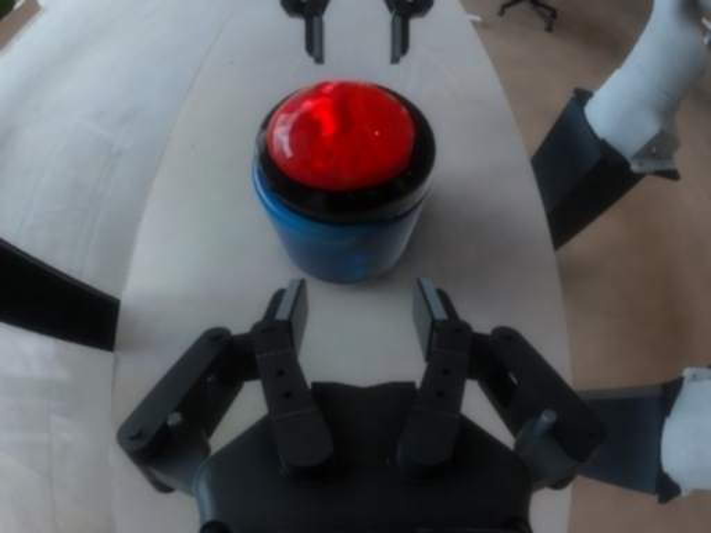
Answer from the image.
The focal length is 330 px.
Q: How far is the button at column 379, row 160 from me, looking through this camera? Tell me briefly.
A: Approximately 151 mm.
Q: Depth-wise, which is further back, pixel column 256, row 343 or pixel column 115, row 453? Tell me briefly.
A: Pixel column 115, row 453 sits farther back.
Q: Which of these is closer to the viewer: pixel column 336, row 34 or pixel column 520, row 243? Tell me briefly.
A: Closer: pixel column 520, row 243
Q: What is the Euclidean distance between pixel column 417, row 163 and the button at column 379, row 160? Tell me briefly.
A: Estimated: 23 mm.
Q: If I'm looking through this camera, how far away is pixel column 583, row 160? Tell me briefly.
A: 448 mm or so.
